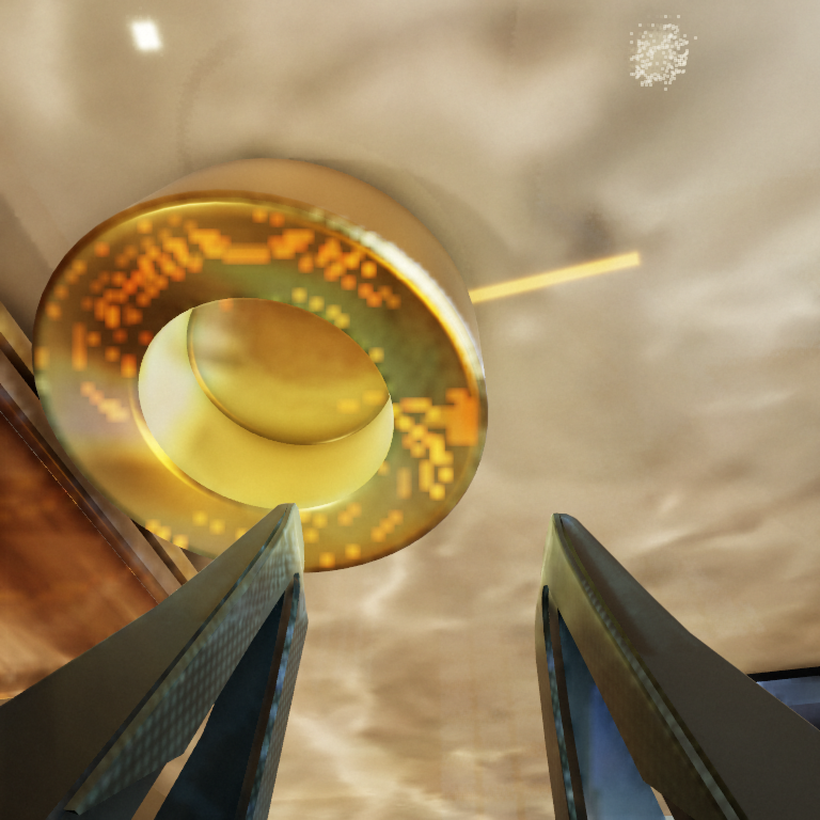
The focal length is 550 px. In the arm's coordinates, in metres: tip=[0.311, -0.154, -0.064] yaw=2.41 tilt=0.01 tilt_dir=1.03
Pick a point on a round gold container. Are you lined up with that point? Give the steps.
Round gold container: at (187, 385)
Where the gripper would land: (422, 435)
Offset right in the image ≈ -0.063 m
Offset up in the image ≈ -0.003 m
Image right, in the arm's axes = (cos(yaw), sin(yaw)) = (cos(2.41), sin(2.41)) = (-0.744, 0.668)
Image up, in the arm's axes = (-sin(yaw), cos(yaw)) = (-0.668, -0.744)
Move = offset right · image right + offset up · image up = -0.063 · (-0.744, 0.668) + (-0.003) · (-0.668, -0.744) = (0.049, -0.040) m
New position = tip + move = (0.311, -0.154) + (0.049, -0.040) = (0.360, -0.194) m
Distance to move = √(0.049² + (-0.040)²) = 0.063 m
Lined up (within 0.02 m)? 0.063 ≥ 0.02, so no
